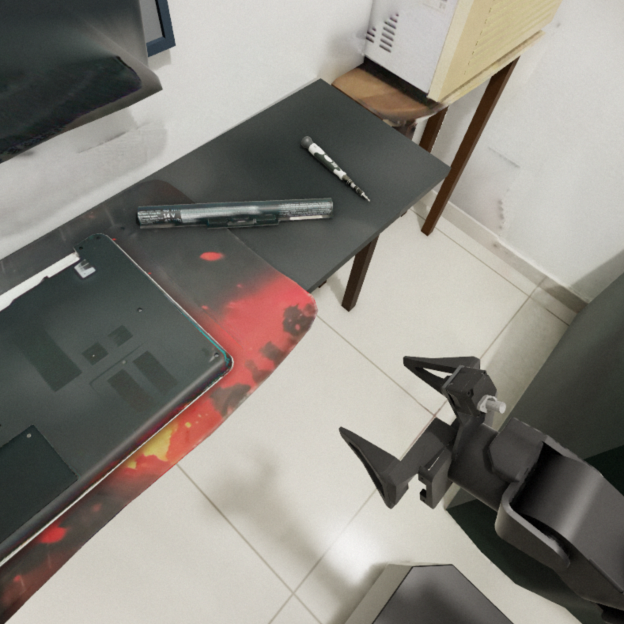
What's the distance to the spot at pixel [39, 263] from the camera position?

56.9 centimetres

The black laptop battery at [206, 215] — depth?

61.5 centimetres

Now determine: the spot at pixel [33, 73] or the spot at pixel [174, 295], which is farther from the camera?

the spot at pixel [174, 295]

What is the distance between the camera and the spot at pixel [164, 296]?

53.5 centimetres

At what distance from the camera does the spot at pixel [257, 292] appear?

57.6 centimetres

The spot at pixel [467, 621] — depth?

83.1 centimetres

